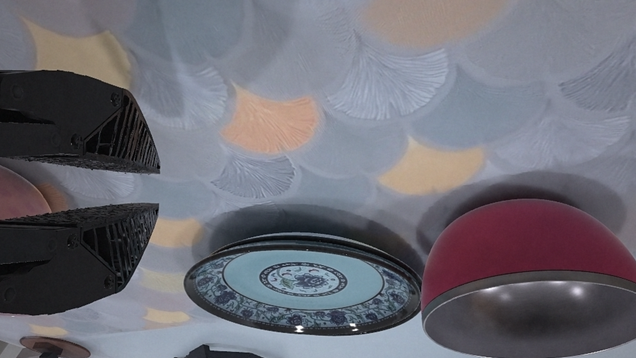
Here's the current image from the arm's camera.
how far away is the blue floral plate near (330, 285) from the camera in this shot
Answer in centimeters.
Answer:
35cm
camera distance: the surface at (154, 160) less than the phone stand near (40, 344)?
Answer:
Yes
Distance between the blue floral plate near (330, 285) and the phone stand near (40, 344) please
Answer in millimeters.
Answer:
463mm
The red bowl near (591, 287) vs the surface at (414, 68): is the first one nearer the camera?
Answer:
No
